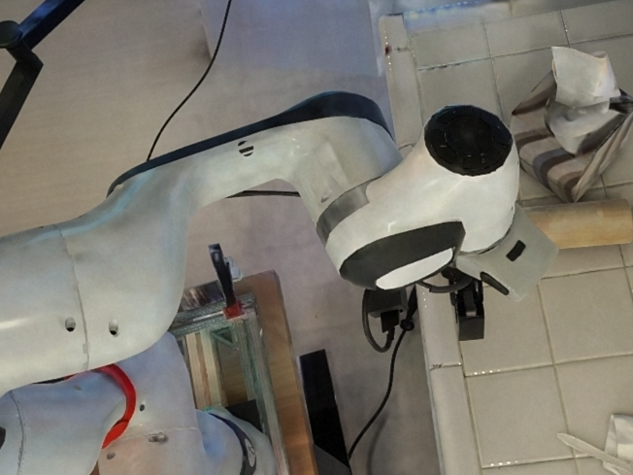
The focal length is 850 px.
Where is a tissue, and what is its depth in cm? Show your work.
Position in the image: (591, 84)
Endpoints: (554, 77), (613, 74)
Size in pixels = √((613 − 554)² + (77 − 74)²) = 59 px
Physical size ≈ 6.9 cm
Distance = focal length × physical size / size in pixels = 850 × 6.9 / 59 = 99.4 cm
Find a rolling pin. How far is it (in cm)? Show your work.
Position in the image: (596, 227)
Endpoints: (610, 199), (614, 243)
Size in pixels = √((614 − 610)² + (243 − 199)²) = 44 px
Physical size ≈ 5.6 cm
Distance = focal length × physical size / size in pixels = 850 × 5.6 / 44 = 108.2 cm
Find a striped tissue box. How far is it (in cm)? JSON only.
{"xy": [551, 145], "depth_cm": 104.3}
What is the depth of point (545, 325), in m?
1.086
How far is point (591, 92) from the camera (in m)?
1.042
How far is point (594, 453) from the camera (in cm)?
101.7
